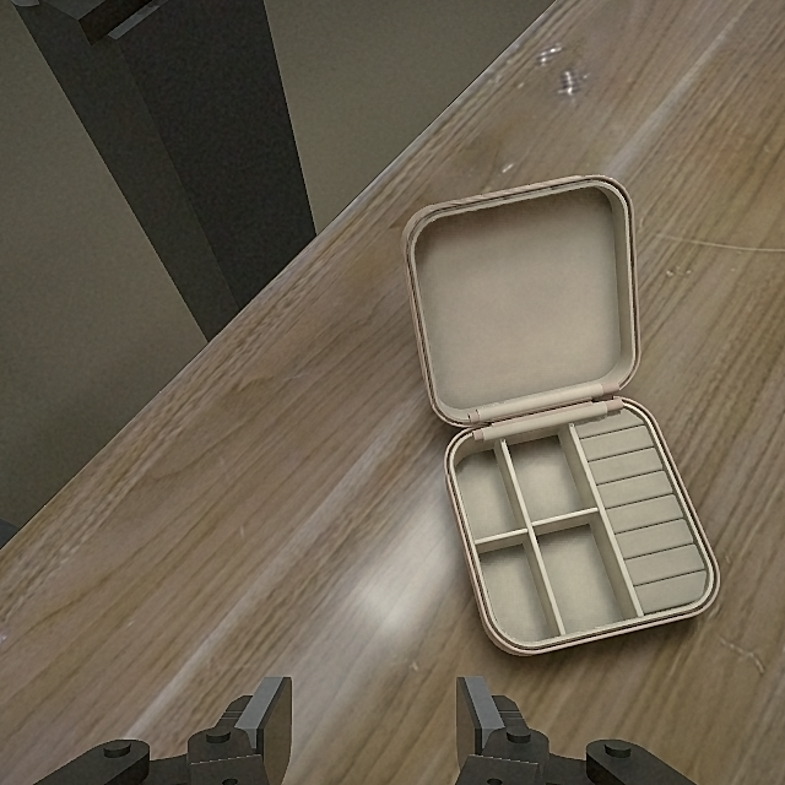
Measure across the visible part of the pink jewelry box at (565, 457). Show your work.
Actual size ~ 19.7 cm
Endpoints: (502, 190), (608, 636)
Size in the image = sqrt((608 - 502)**2 + (636 - 190)**2) = 458 px
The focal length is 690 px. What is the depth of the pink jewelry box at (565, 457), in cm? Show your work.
Distance from the camera = focal length * actual size / size in the image = 690 * 19.7 / 458 = 29.7 cm
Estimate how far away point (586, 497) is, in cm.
31.0
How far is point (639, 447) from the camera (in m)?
0.309
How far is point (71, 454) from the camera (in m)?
1.293
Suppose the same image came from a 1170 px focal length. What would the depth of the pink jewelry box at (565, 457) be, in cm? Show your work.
Distance from the camera = focal length * actual size / size in the image = 1170 * 19.7 / 458 = 50.3 cm
